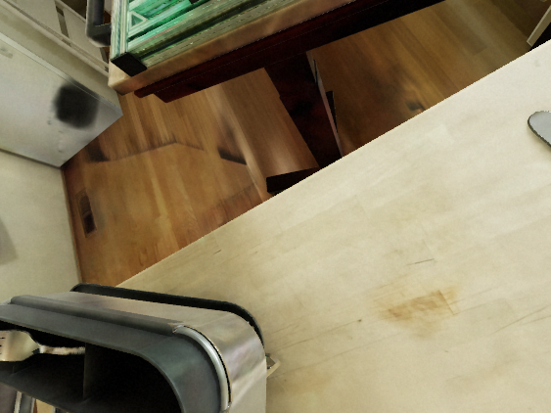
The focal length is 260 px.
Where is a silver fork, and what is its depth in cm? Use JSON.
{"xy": [18, 347], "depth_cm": 23.0}
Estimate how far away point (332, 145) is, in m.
0.797
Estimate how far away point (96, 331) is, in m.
0.198
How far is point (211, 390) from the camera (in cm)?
17.4
